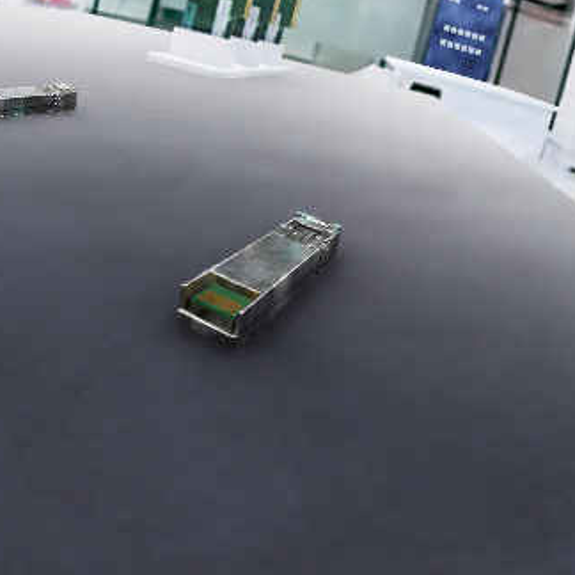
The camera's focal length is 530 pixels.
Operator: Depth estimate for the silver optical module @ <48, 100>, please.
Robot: approx. 20.3 cm
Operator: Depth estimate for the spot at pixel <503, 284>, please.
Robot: approx. 15.1 cm
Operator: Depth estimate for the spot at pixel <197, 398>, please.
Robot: approx. 8.5 cm
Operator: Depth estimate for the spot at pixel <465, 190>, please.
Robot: approx. 25.1 cm
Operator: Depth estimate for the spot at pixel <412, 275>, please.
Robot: approx. 14.6 cm
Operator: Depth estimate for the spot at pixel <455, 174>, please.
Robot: approx. 28.1 cm
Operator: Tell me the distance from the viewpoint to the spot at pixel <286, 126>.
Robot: approx. 29.9 cm
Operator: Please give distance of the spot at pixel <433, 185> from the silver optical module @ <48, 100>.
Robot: approx. 18.5 cm
